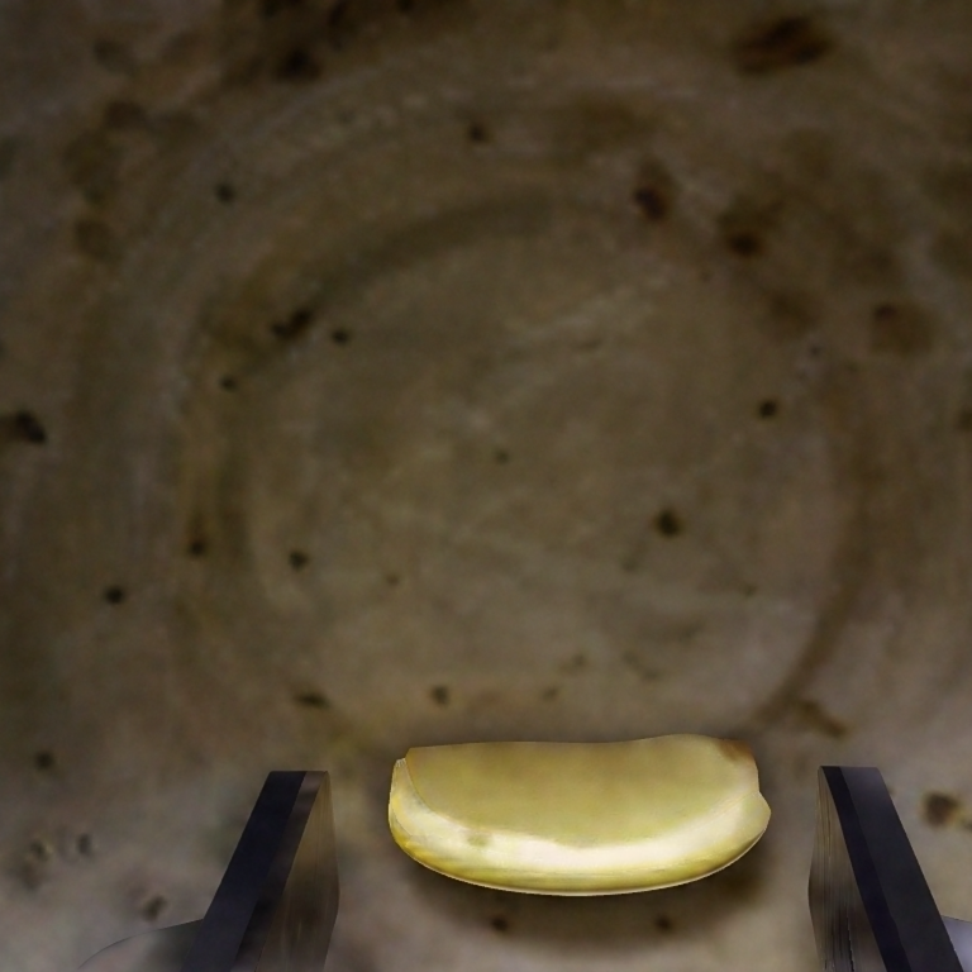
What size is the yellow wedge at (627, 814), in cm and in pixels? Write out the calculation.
Real span ≈ 5.4 cm
Endpoints: (389, 825), (770, 809)
Span in pixels = √((770 - 389)² + (825 - 809)²) = 381 px
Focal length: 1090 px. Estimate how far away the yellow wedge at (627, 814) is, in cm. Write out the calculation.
Distance from the camera = focal length · real span / span in pixels = 1090 · 5.4 / 381 = 15.4 cm
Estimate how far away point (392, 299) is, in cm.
13.9
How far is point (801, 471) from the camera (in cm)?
14.7
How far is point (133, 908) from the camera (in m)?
0.15
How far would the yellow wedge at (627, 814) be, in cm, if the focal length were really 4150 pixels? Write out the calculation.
Distance from the camera = focal length · real span / span in pixels = 4150 · 5.4 / 381 = 58.8 cm
